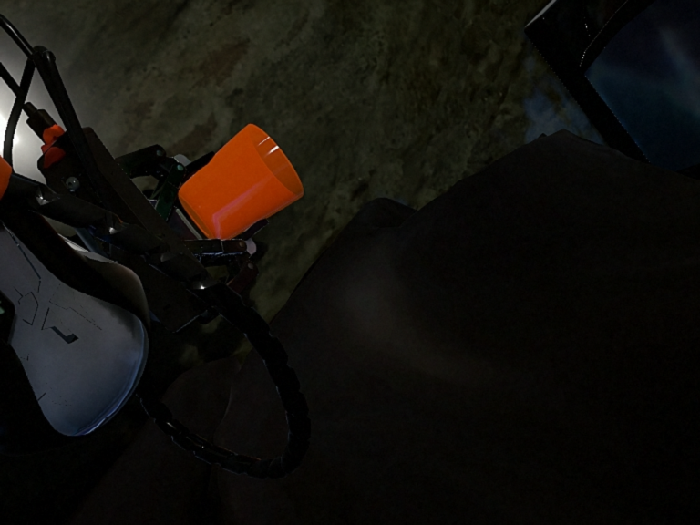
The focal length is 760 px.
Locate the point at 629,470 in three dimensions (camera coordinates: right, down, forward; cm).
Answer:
(15.2, 11.3, 41.2)

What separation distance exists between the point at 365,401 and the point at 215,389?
131 mm

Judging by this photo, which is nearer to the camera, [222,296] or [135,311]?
[222,296]

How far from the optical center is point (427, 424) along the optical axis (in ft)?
1.75

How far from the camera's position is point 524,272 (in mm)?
654

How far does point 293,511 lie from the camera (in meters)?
0.52

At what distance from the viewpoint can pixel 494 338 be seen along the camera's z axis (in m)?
0.58

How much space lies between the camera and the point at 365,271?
2.124ft

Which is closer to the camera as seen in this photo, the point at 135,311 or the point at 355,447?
the point at 135,311

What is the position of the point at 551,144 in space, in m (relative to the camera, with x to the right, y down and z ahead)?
(0.195, -0.114, 0.732)

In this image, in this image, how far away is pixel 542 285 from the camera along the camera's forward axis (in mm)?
611

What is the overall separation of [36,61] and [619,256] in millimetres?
433

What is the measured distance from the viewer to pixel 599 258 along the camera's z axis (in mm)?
602

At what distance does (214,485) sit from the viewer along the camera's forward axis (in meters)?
0.61

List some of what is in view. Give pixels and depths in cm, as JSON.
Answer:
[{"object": "orange cup", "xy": [227, 185], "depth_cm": 60.6}]

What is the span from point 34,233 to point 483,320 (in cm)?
39.3

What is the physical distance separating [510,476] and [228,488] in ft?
0.74
